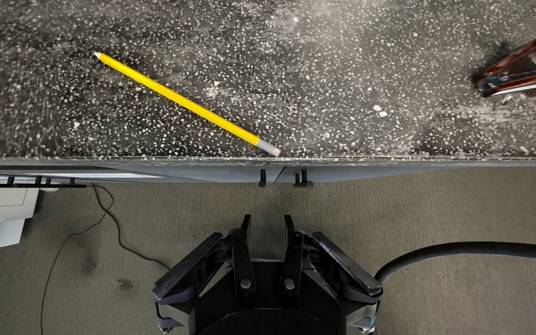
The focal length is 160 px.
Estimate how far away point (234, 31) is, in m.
0.145
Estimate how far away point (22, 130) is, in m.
0.134
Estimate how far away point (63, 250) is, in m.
0.944
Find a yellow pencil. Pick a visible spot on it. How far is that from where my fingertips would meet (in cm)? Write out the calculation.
Where the fingertips would meet: at (267, 223), depth ≈ 19.3 cm
Yellow pencil: at (249, 137), depth ≈ 12.4 cm
Forward = object depth - fingertip depth = 12.4 - 19.3 = -6.9 cm
Right of the fingertips ≈ -1.5 cm
Down from the fingertips ≈ -9.2 cm
Straight-line distance = √(forward² + right² + down²) = √((-6.9)² + (-1.5)² + (-9.2)²) = 11.6 cm
